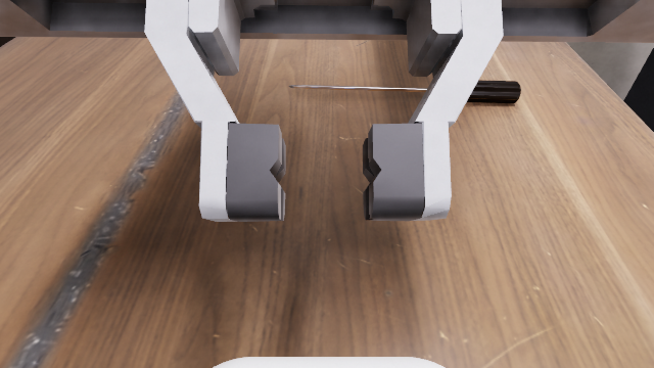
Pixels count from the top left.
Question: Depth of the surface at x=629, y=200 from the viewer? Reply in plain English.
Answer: Looking through the camera, the surface at x=629, y=200 is about 32.2 cm away.

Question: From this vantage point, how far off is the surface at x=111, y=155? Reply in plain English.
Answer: From the lens, the surface at x=111, y=155 is about 35.5 cm away.

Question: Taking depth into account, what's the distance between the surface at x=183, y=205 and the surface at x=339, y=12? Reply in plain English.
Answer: Going straight from the surface at x=183, y=205 to the surface at x=339, y=12 covers 24.4 cm.

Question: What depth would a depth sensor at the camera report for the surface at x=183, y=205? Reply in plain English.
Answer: In this image, the depth of the surface at x=183, y=205 is roughly 31.0 cm.

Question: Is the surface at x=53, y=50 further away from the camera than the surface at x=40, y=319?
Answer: yes

